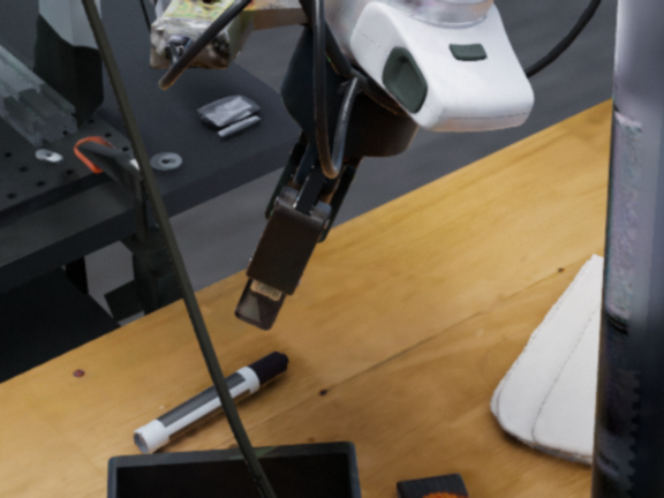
What's the camera depth reading for the washer located at (160, 166)? Report lengths in feet. 5.1 feet
Find which of point (325, 203) and point (380, 442) lies farther from the camera. point (380, 442)
Is point (385, 62) or is point (402, 274) the farther one from the camera? point (402, 274)
How far is point (52, 384) from where the picture was taken? Report lengths in feet. 4.4 feet
Compared with point (247, 314), is point (399, 427) closer to the camera? Yes or no? no
